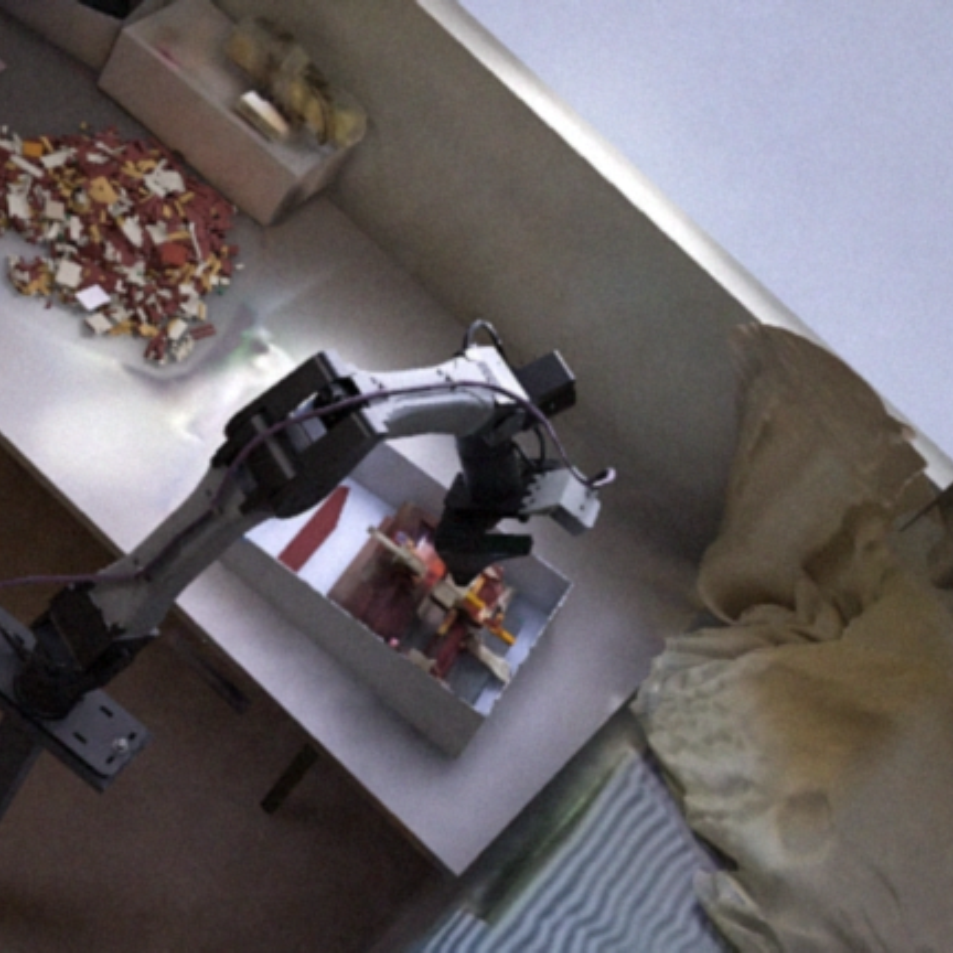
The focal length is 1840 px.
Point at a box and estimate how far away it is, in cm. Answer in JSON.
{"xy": [177, 51], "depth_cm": 225.6}
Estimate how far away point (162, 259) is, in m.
2.129
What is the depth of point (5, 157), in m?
2.118
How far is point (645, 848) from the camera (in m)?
2.049
